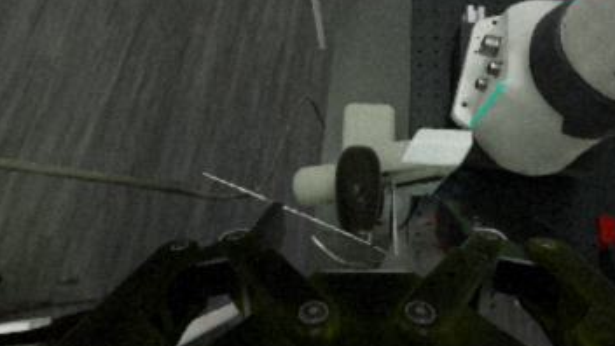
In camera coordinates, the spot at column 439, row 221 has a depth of 13.7 centimetres.
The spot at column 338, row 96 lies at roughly 41.5 centimetres from the camera.
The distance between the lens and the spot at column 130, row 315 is 7.9 centimetres.
